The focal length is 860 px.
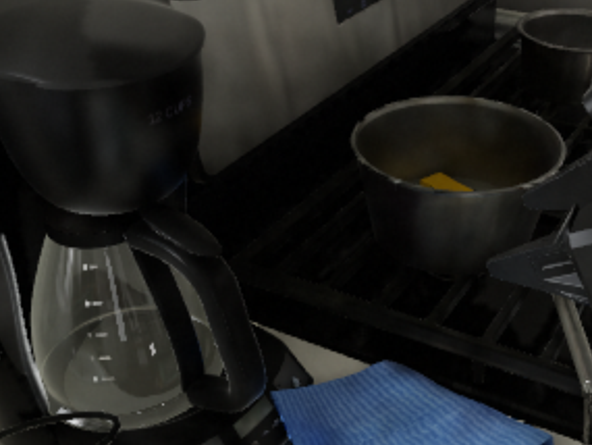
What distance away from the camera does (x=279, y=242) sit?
2.722 ft

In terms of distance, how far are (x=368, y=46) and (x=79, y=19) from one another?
0.496m

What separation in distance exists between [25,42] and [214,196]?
1.088 feet

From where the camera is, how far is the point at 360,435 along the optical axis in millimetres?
646

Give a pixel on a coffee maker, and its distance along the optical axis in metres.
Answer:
(13, 105), 0.498 metres

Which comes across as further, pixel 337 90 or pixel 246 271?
pixel 337 90

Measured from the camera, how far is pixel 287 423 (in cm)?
62.7

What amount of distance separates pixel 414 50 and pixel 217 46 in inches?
16.23

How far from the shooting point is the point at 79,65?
0.485m

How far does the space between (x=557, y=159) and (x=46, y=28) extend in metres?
0.451

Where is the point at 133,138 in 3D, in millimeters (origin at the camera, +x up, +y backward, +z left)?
(48, -510, 91)

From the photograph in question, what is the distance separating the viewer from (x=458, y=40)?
4.035ft

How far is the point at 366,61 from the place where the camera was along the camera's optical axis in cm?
96.0

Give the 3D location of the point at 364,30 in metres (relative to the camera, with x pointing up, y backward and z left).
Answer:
(0.211, -0.950, -0.077)

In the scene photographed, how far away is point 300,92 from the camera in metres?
0.864

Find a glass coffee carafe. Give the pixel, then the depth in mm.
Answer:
(165, 331), 593 mm

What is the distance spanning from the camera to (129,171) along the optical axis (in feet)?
1.714
